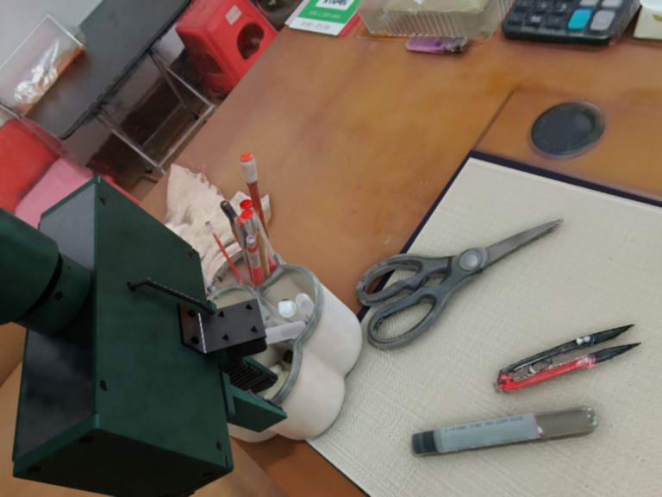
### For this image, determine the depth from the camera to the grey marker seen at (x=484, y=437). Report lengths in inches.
14.6

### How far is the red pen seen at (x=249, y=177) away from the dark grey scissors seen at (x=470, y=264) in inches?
7.7

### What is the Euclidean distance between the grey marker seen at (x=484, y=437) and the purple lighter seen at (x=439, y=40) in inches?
17.4

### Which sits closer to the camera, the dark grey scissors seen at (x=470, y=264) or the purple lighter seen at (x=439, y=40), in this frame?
dark grey scissors

